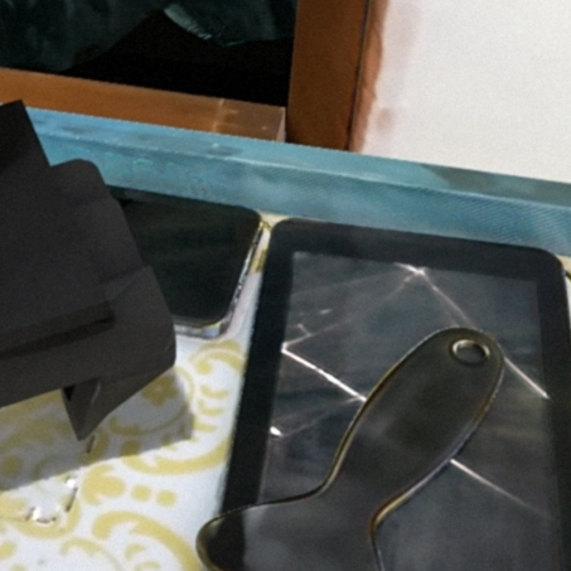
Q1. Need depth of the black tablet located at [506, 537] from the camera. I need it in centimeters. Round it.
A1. Approximately 35 cm

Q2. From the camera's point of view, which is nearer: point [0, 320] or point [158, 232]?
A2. Point [0, 320]

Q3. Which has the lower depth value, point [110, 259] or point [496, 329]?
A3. Point [110, 259]

